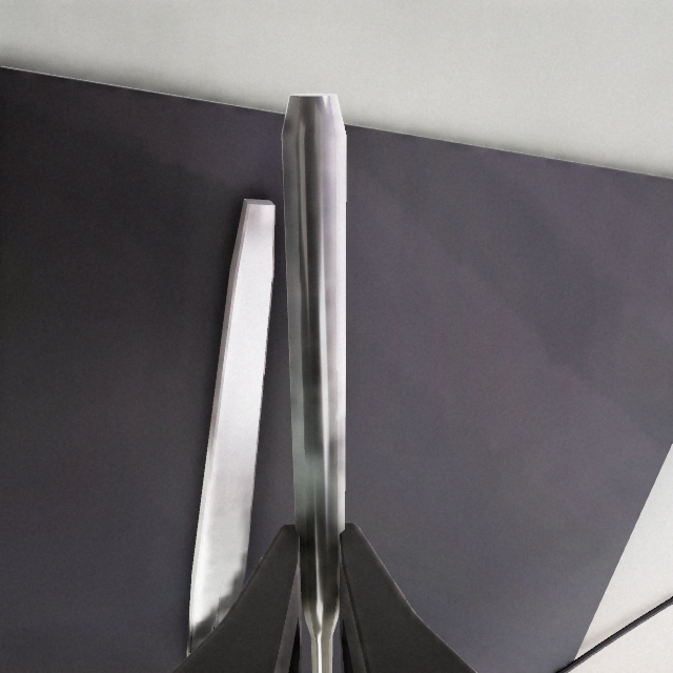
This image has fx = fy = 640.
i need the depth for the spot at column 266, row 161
The camera is 135 millimetres from the spot at column 266, row 161.

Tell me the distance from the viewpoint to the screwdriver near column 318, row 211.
Around 81 millimetres.

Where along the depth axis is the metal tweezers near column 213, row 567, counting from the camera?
Roughly 168 millimetres.

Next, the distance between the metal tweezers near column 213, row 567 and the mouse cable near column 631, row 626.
The distance is about 181 millimetres.

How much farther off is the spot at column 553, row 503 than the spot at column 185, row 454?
By about 51 millimetres.

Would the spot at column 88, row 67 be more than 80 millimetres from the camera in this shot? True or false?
True.

